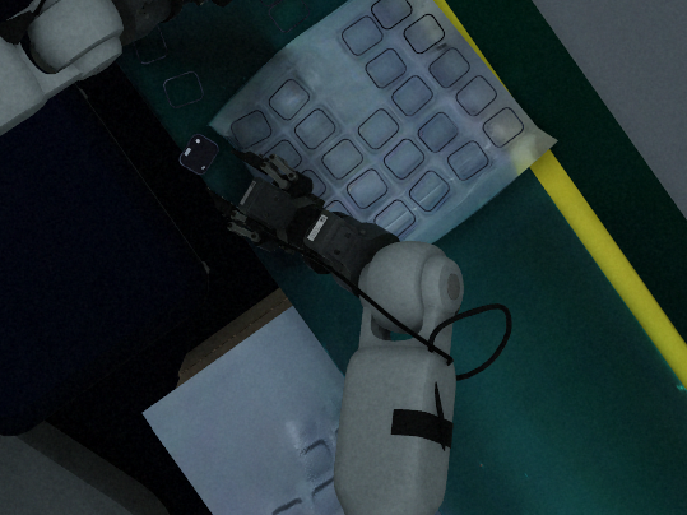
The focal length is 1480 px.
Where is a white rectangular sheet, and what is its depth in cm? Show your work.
Position in the image: (323, 59)
Opposite edges: (300, 34), (458, 225)
Span in the image = √((458 − 300)² + (225 − 34)²) = 248 px
True span ≈ 29.3 cm
Depth = focal length × true span / span in the image = 1480 × 29.3 / 248 = 174.9 cm
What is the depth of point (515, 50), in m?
1.785
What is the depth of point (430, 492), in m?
1.405
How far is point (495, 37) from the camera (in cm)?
178.4
